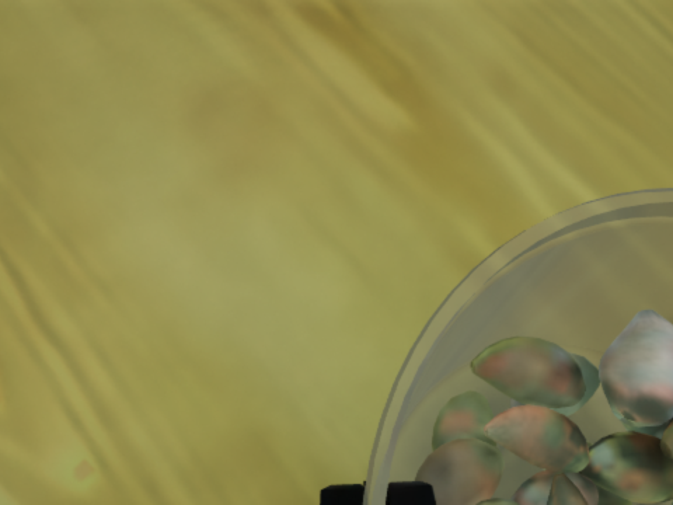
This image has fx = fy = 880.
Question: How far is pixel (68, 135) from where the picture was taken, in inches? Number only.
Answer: 11.0

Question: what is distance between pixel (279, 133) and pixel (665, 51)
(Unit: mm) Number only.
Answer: 149

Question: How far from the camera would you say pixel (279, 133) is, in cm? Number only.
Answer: 29.2

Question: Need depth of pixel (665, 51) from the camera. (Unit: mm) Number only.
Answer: 327

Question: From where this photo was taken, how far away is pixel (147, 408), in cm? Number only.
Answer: 25.9

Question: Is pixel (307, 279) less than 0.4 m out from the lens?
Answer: Yes

